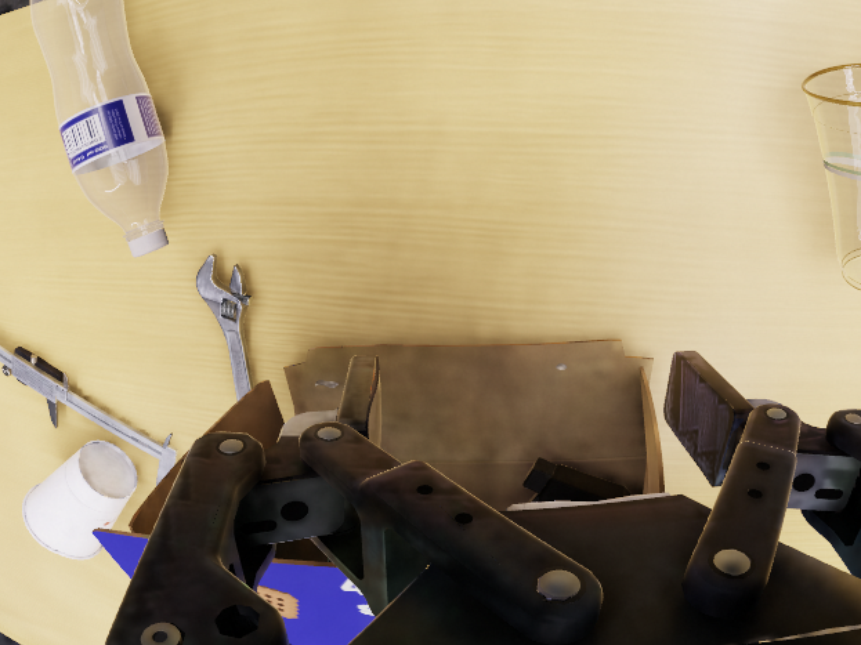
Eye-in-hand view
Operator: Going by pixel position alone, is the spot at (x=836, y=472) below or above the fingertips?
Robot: Below.
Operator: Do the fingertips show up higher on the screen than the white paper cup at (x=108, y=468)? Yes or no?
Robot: Yes.
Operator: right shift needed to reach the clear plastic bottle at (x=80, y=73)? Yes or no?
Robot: No.
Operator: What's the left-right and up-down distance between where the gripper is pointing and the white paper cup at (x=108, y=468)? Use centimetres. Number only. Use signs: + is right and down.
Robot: -30.2, 22.6
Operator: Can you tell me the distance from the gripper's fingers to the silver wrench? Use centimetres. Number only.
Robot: 28.3
